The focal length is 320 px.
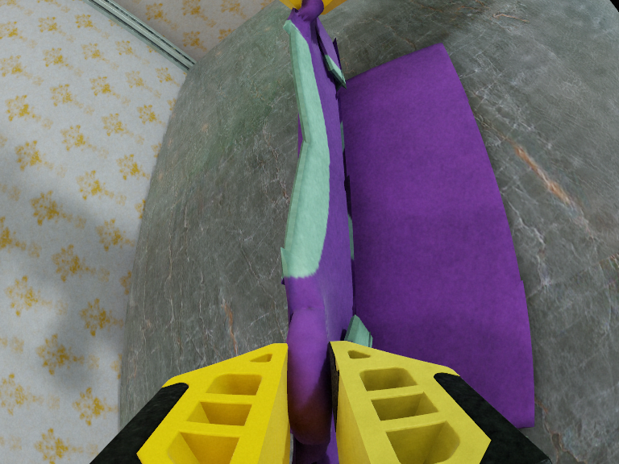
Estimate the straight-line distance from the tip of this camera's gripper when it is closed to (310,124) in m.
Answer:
0.114

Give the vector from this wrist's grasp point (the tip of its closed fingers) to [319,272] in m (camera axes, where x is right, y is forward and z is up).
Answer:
(0.004, 0.029, 0.022)

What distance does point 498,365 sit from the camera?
0.133 m

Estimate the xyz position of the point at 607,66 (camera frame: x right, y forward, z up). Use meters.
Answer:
(0.220, 0.136, 0.122)

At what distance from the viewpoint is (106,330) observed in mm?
413

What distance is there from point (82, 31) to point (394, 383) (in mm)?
795

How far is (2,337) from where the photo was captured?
0.880ft

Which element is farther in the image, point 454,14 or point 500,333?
point 454,14

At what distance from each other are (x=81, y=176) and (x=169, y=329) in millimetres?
330

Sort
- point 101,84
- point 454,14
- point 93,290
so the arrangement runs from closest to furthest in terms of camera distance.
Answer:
point 454,14 < point 93,290 < point 101,84

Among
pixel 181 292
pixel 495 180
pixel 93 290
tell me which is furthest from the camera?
pixel 93 290

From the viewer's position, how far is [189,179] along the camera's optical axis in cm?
41.6

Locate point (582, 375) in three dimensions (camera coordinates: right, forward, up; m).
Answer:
(0.141, 0.108, -0.074)

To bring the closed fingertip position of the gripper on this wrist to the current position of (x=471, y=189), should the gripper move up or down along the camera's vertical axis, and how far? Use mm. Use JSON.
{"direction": "up", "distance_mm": 63}

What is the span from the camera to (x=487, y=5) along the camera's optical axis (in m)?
0.218

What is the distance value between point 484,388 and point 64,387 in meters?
0.505

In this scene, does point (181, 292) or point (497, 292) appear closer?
point (497, 292)

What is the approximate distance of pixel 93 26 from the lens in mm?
484

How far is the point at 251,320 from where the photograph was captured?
0.842 ft

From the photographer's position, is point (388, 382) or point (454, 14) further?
point (454, 14)

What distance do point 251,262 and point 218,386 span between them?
21.7 cm

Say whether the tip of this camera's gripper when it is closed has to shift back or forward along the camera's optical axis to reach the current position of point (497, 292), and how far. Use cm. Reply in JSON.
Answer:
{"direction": "forward", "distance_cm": 5.5}

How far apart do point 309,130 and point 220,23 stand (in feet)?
2.238

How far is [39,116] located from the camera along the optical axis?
1.235 ft

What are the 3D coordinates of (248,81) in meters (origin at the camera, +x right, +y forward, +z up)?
(-0.089, 0.422, 0.220)

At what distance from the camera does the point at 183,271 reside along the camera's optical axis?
1.133 ft

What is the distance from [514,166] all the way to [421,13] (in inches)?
8.41
